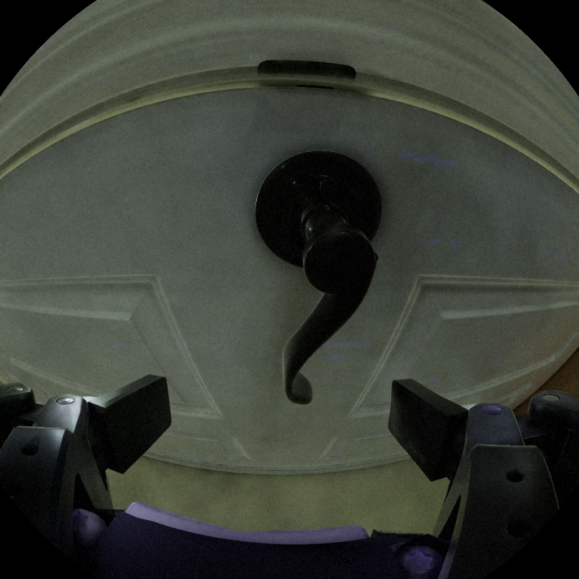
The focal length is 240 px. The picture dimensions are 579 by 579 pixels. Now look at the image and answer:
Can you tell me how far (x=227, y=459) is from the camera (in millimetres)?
513

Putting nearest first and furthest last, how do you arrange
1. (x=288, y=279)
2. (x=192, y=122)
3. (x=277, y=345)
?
(x=192, y=122), (x=288, y=279), (x=277, y=345)

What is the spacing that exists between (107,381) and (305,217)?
33.6 cm

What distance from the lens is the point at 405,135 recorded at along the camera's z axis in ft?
0.302

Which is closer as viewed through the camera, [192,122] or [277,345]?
[192,122]

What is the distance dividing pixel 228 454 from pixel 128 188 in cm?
57.6

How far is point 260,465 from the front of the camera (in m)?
0.555

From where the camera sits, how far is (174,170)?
0.101m

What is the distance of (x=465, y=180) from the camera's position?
103mm

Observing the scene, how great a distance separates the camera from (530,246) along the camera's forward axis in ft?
0.421

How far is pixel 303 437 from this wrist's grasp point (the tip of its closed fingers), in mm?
341

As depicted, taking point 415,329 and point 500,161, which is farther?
point 415,329

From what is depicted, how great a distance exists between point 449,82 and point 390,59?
0.103 ft

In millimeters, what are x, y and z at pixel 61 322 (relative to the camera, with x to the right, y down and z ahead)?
(-244, 35, 173)

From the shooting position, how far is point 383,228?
125 millimetres

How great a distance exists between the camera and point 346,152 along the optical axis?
100 millimetres

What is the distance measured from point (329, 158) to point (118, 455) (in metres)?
0.133

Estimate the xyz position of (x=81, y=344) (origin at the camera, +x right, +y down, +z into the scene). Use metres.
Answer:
(-0.237, 0.063, 0.195)

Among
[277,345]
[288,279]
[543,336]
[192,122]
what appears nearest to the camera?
[192,122]

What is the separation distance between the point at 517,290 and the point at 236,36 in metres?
0.305

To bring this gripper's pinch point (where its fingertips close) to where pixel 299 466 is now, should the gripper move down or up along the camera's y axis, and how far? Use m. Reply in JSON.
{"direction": "down", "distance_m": 0.471}

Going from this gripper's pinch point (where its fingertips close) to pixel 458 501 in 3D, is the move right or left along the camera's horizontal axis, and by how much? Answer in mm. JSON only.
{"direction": "right", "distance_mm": 28}

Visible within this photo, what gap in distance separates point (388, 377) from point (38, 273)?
0.379 m

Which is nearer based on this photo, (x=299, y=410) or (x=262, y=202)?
(x=262, y=202)

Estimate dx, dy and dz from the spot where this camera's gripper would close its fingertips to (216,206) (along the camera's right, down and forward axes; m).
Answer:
(-0.034, -0.087, 0.024)

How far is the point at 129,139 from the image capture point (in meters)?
0.087

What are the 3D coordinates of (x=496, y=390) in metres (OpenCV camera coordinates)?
(0.432, 0.210, 0.336)
